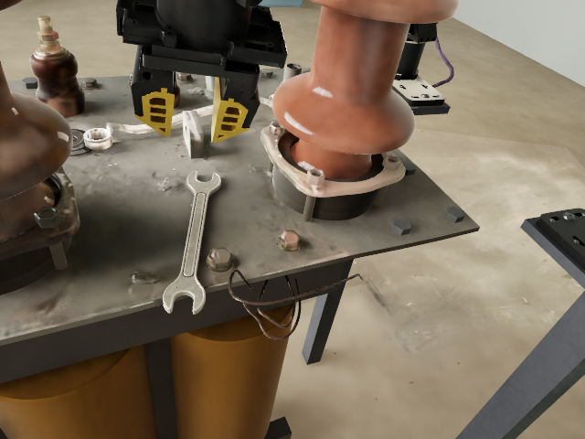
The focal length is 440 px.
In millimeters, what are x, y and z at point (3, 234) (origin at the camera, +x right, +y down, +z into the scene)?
(-204, 11, 309)

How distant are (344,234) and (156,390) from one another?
469mm

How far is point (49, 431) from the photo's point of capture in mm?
551

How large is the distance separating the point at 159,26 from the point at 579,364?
1.666ft

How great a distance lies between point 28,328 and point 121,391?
0.323 metres

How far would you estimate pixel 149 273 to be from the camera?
1.157ft

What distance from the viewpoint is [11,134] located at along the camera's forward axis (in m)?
0.278

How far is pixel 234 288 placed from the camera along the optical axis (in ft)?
1.812

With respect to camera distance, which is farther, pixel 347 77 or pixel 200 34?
pixel 347 77

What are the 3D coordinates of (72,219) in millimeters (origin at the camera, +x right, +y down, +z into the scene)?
(-163, 0, 325)

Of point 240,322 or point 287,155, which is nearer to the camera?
point 287,155

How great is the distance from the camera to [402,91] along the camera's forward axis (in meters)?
0.670

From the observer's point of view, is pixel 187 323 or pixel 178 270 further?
pixel 187 323

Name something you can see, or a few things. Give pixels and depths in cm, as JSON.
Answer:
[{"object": "clamp ring", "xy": [360, 189], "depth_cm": 40.3}, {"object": "silver ring spanner", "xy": [103, 143], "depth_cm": 46.1}, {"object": "silver open end wrench", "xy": [186, 275], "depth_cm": 35.1}, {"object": "grey metal lug", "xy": [195, 133], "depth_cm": 46.7}, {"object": "small brown bushing", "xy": [59, 92], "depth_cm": 49.3}]

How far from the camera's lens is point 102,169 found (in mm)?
448

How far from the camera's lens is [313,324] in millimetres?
1173

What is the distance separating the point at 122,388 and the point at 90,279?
305mm

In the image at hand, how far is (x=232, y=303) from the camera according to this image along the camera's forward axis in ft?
1.873
